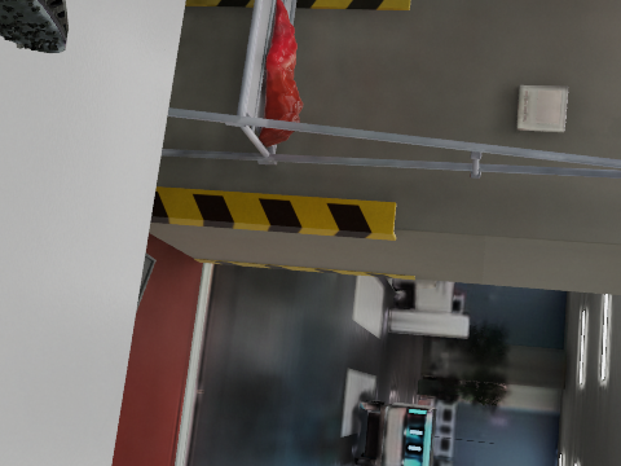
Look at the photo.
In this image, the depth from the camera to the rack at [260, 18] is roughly 6.3ft.
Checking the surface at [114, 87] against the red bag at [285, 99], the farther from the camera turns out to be the red bag at [285, 99].
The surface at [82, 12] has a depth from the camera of 1.6ft.
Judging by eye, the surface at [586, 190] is 6.7ft from the camera.
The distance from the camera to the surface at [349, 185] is 7.1ft.
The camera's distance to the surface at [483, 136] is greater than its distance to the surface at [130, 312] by 5.1ft.
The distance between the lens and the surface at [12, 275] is 1.4ft.
